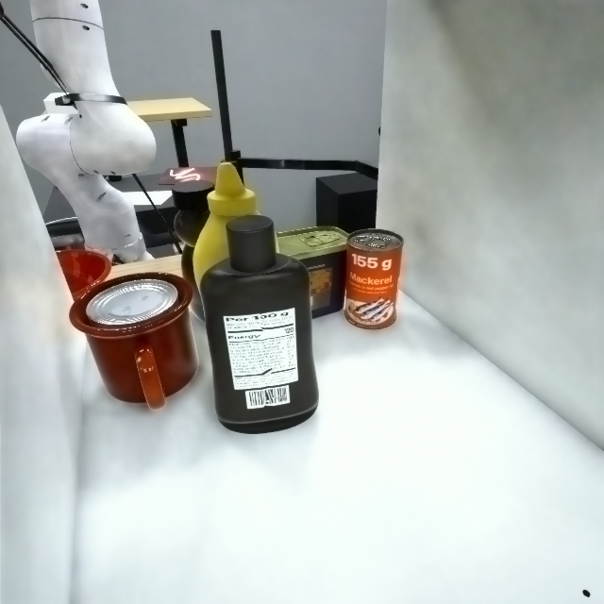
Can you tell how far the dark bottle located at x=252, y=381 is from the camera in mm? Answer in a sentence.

The z-distance from the camera to the dark bottle located at x=252, y=381 is 286 mm.

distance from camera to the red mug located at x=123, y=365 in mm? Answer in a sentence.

In this image, the depth of the red mug located at x=123, y=365 is roughly 315 mm.

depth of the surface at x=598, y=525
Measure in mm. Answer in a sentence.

In this image, the depth of the surface at x=598, y=525 is roughly 244 mm.

